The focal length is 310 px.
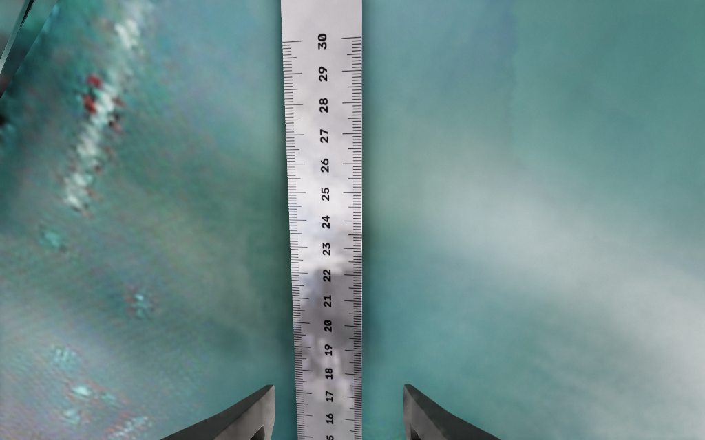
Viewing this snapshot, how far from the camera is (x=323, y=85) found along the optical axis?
0.341 feet

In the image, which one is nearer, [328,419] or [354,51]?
[354,51]

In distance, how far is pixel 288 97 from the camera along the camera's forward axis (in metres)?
0.106

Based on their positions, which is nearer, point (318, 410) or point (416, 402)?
point (416, 402)

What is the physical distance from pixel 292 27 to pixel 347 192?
0.188 feet

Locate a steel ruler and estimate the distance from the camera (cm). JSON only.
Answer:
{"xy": [317, 247], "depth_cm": 11.4}

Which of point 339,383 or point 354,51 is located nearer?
point 354,51

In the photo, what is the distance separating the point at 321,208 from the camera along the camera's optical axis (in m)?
0.111

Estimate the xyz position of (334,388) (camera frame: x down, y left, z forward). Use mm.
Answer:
(66, 7, 122)

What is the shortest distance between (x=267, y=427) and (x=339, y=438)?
0.032 metres

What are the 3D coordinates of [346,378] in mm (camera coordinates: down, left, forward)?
(61, 2, 121)

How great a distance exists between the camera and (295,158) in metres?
0.109

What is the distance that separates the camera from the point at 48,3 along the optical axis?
0.331ft

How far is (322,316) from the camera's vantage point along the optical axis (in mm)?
118

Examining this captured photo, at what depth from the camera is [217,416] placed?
0.284 ft

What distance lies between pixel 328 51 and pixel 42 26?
3.75 inches

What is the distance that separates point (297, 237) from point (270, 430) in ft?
0.236

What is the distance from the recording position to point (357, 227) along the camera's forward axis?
11.0 cm
